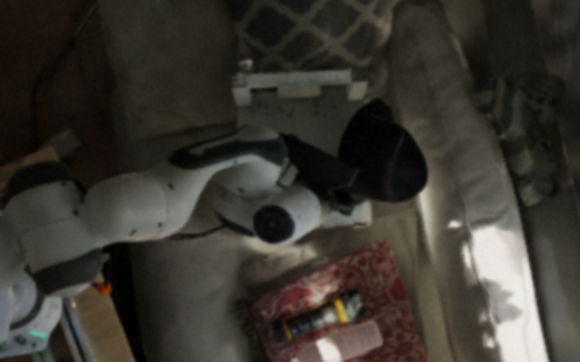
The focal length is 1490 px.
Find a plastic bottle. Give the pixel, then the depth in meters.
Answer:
[316, 357], 3.136 meters

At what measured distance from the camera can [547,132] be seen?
3015 mm

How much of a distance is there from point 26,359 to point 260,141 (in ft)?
2.523

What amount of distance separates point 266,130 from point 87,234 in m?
0.410

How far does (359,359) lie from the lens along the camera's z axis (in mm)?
3159

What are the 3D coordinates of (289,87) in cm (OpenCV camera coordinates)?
(-0.2, -18.5, 296.5)

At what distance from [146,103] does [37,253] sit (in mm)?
1078

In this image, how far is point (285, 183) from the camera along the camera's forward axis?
308.6 centimetres

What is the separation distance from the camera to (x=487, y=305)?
2917mm

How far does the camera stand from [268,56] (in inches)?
127.12

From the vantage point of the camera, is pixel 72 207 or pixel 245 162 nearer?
pixel 72 207

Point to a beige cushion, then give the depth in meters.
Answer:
[156, 68], 3.288 meters

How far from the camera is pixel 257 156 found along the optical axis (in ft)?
8.325

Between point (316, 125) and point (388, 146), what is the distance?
1.083 ft

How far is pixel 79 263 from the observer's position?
2304 mm

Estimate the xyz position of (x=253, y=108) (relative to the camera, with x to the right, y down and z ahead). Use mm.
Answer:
(-75, -150, 3101)

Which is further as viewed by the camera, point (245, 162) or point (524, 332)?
point (524, 332)

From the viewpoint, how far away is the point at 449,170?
301.2 cm

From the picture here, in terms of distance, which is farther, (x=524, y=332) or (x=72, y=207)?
(x=524, y=332)
